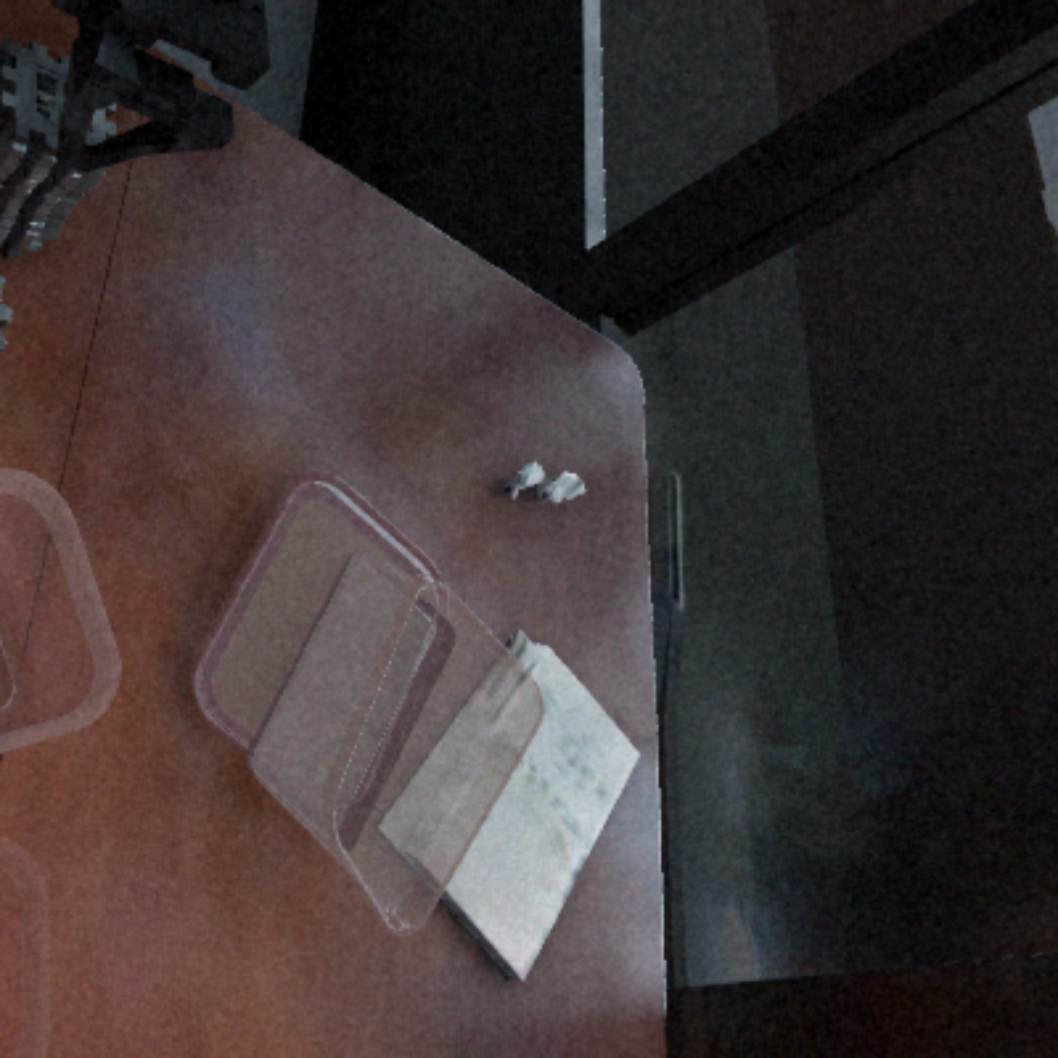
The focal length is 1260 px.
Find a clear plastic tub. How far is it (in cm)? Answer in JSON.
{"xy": [371, 686], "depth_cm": 61.6}
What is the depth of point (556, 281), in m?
1.41
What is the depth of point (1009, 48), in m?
1.04
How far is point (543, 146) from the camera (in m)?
1.54
